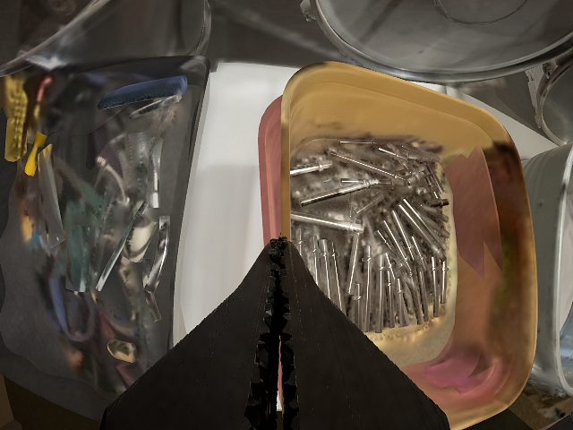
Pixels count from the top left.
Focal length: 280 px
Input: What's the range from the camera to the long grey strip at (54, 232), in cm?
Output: 21 cm
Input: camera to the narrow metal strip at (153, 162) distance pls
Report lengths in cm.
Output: 23 cm
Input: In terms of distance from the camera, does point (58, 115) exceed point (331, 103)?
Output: Yes
